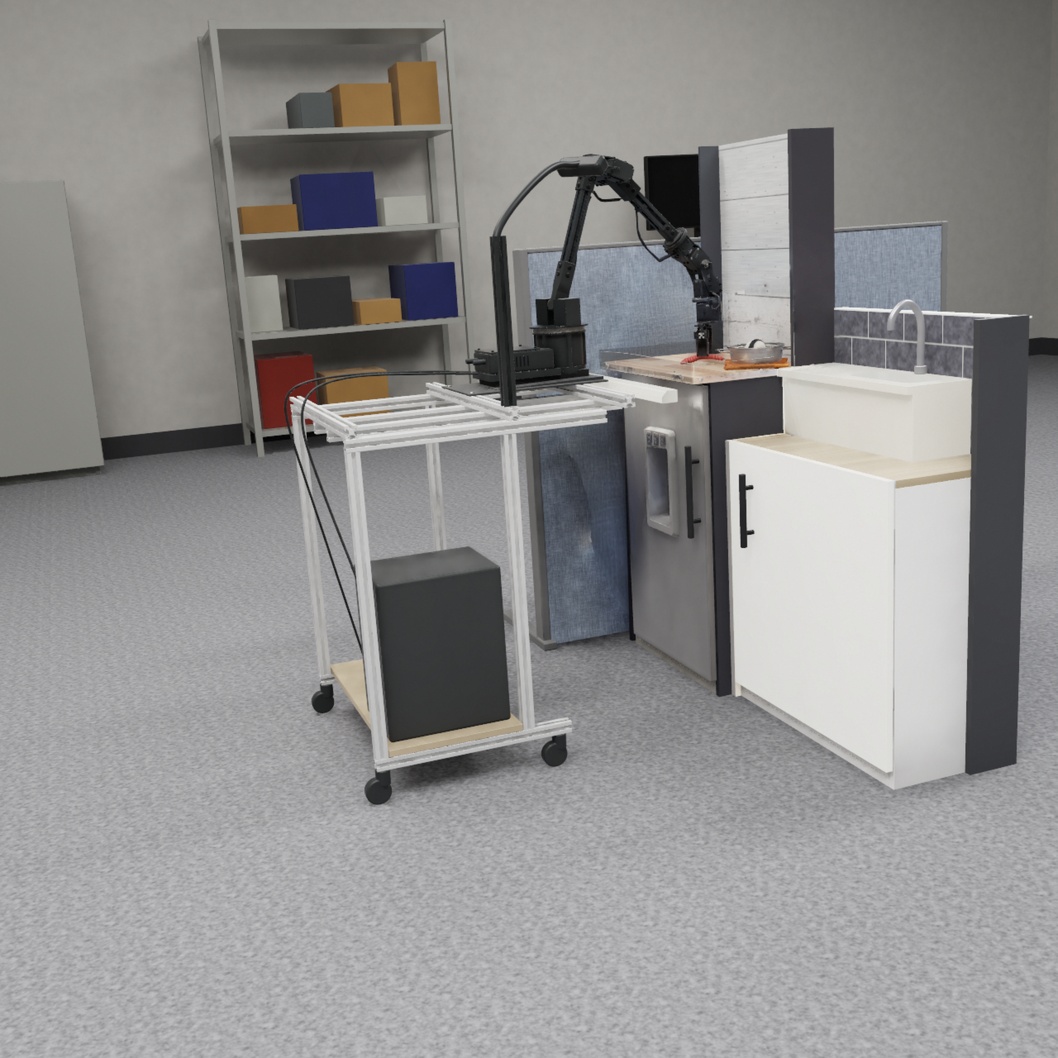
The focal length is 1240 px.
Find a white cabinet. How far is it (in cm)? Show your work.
Location: (805, 597)
Opposite edges: (811, 459), (811, 728)
Size in pixels = 728 - 459 = 269 px
Physical size ≈ 45.5 cm
Depth = focal length · physical size / size in pixels = 1240 · 45.5 / 269 = 209.7 cm
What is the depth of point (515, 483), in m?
1.924
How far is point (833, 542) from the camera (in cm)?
192.9
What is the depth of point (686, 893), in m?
1.632
